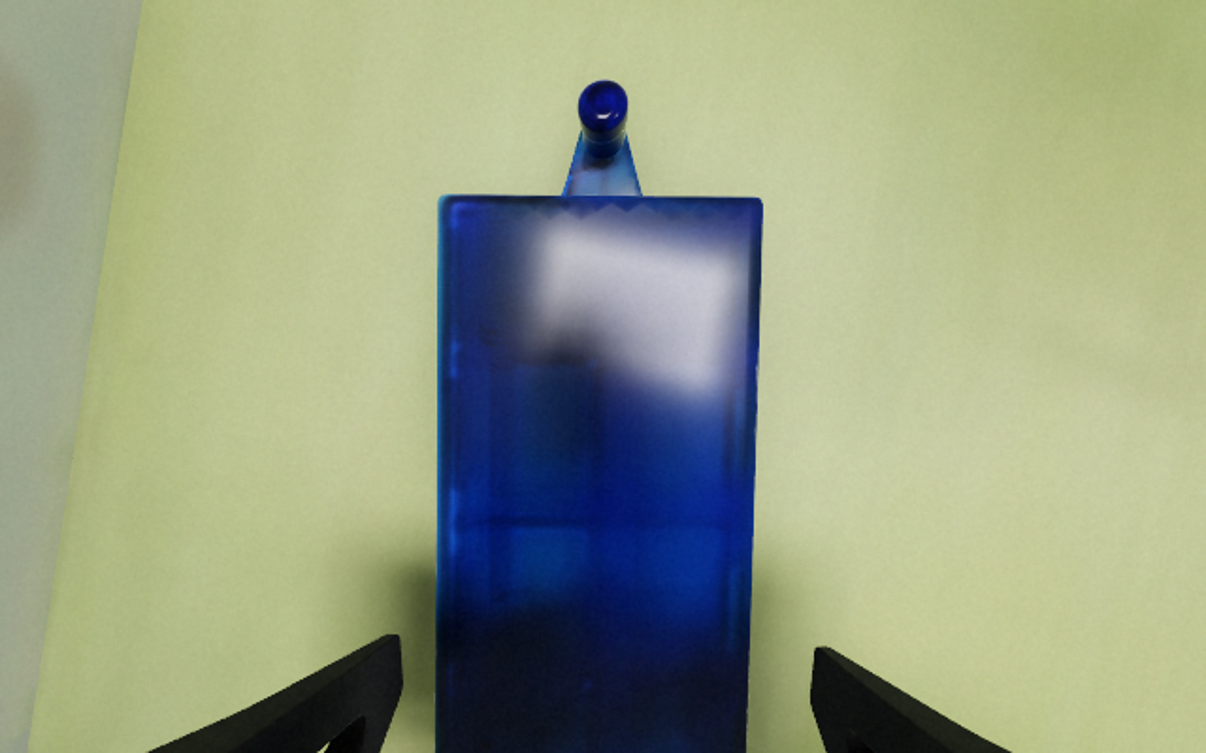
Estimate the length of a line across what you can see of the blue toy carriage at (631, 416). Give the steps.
Real size: about 7.3 cm
Opposite edges: (437, 415), (757, 417)
Apparent size = sqrt((757 - 437)^2 + (417 - 415)^2) = 320 px
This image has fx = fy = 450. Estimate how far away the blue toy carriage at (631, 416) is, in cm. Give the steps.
Distance from the camera = focal length * real size / apparent size = 450 * 7.3 / 320 = 10.3 cm
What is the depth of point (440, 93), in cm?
14.4
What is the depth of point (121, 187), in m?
0.146
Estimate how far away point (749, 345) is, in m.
0.103
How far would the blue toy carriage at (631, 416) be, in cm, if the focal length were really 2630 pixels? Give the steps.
Distance from the camera = focal length * real size / apparent size = 2630 * 7.3 / 320 = 60.0 cm
